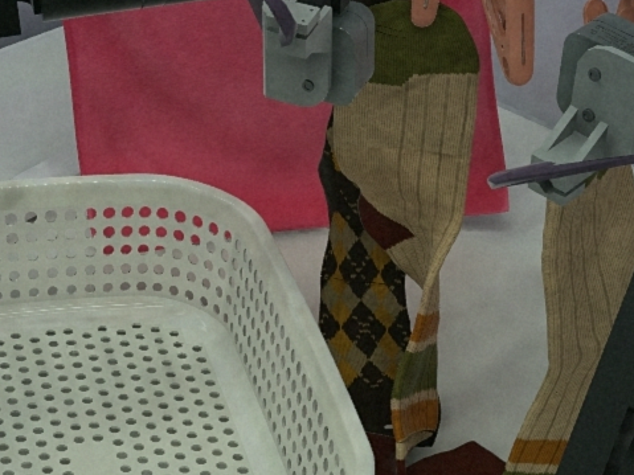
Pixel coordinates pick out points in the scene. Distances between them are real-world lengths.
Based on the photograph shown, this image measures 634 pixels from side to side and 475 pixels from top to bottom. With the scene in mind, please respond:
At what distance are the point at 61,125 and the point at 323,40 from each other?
60.1cm

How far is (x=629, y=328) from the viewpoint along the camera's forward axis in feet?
1.44

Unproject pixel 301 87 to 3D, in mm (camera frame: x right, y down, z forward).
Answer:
(-7, -68, 849)

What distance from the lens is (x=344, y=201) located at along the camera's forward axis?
3.642 ft

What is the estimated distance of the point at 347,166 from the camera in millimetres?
1024

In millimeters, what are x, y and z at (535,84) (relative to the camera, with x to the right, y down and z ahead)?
(175, -123, 1501)

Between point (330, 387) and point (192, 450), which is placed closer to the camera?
point (330, 387)

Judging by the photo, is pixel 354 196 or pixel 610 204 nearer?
pixel 610 204

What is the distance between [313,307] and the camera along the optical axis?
3.954 ft

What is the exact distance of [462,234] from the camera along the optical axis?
1.30 metres

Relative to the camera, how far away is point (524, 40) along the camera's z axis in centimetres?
91.4

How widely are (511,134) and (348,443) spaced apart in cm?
53.9

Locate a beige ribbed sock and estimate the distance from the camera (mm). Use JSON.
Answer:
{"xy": [413, 105], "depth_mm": 992}

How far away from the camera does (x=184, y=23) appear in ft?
3.99

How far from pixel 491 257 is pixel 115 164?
0.864 feet

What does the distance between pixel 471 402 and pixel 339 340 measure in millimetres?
90

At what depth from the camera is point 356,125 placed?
1.00 metres
